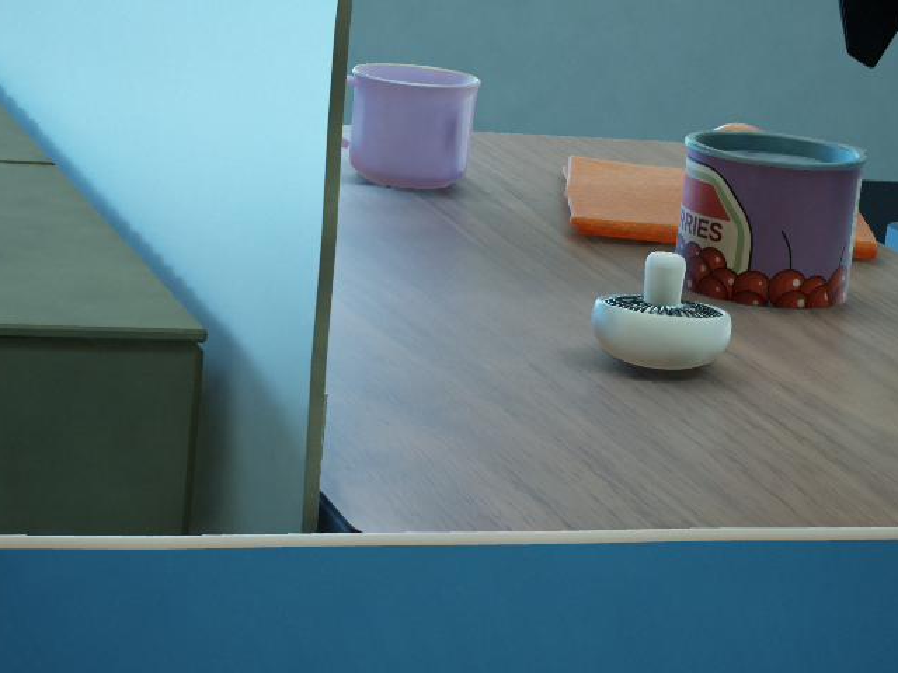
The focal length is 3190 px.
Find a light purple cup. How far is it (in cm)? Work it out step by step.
Pixel: (403, 150)
Edge pixels: (352, 120), (471, 132)
Apparent size = √((471 - 352)² + (132 - 120)²) = 120 px
Actual size ≈ 4.9 cm
Depth = focal length × actual size / apparent size = 3190 × 4.9 / 120 = 130.3 cm
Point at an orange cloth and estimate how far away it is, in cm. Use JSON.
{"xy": [633, 205], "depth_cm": 127.4}
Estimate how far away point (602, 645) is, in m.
0.820
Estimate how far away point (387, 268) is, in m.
1.144
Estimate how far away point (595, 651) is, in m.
0.820
